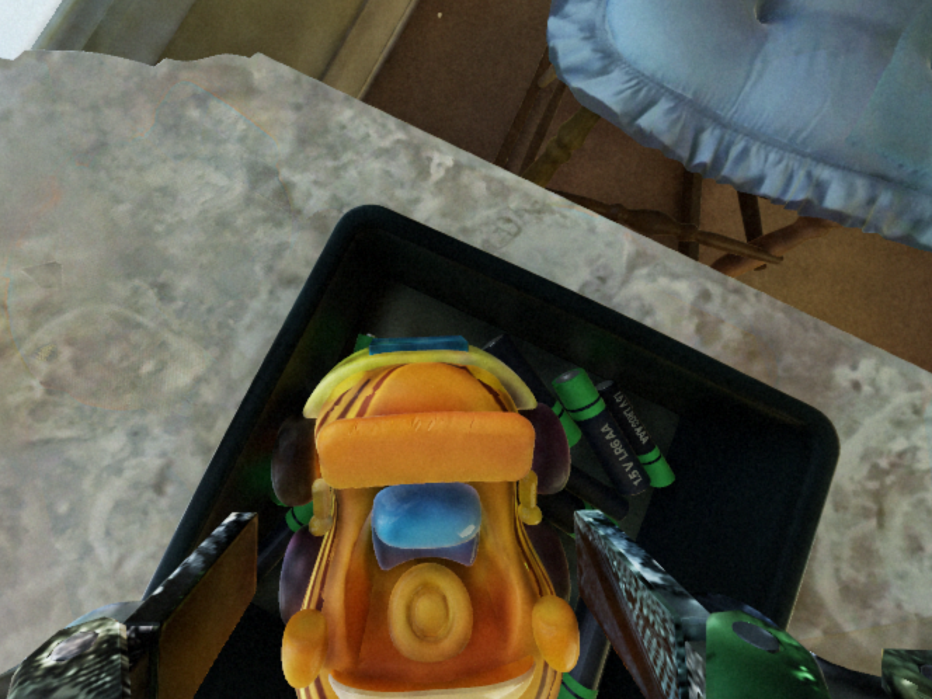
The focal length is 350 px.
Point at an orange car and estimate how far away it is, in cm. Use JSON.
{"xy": [414, 444], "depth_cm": 7.5}
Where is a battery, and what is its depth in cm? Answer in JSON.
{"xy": [607, 497], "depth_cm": 13.6}
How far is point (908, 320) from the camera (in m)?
0.746
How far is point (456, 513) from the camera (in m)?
0.083
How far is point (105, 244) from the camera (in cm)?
16.3
